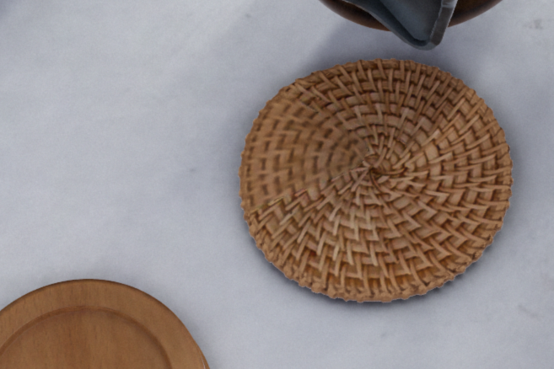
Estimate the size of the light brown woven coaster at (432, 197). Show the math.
Physical size: about 10.0 cm
Edge pixels: (239, 186), (511, 174)
Size in the image = sqrt((511 - 239)^2 + (186 - 174)^2) = 272 px
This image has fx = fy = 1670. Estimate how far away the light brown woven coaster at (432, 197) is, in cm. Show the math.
Distance = focal length * physical size / size in the image = 1670 * 10.0 / 272 = 61.4 cm
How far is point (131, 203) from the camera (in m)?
0.634
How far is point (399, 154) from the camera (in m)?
0.622
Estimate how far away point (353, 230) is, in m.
0.611
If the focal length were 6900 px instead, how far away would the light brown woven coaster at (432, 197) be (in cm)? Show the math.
Distance = focal length * physical size / size in the image = 6900 * 10.0 / 272 = 253.7 cm
